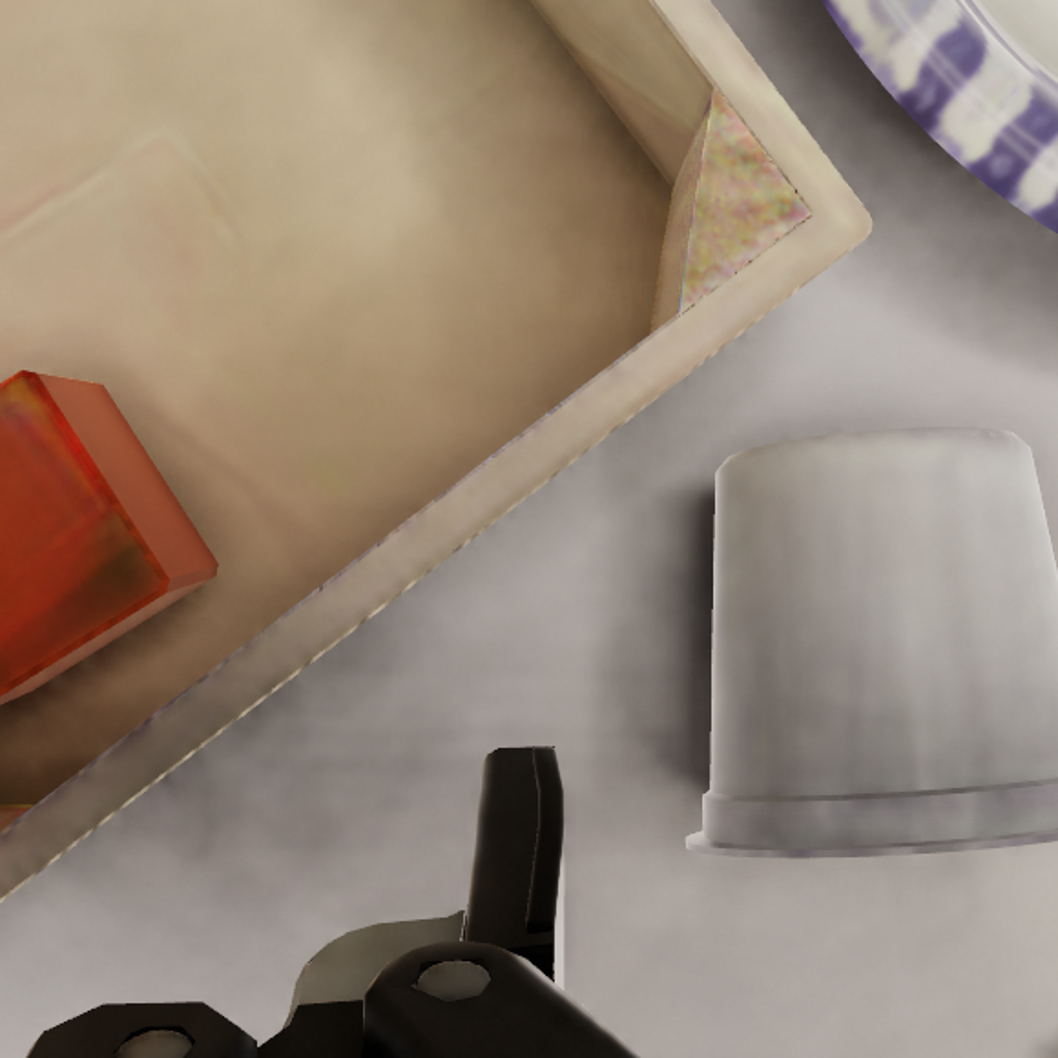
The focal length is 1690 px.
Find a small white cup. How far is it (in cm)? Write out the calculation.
Location: (914, 611)
Endpoints: (886, 428), (910, 855)
Span in pixels = √((910 - 886)² + (855 - 428)²) = 428 px
Actual span ≈ 4.5 cm
Distance = focal length · actual span / span in pixels = 1690 · 4.5 / 428 = 17.8 cm
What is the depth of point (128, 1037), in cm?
11.0
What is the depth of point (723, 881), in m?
0.219
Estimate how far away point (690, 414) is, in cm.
21.8
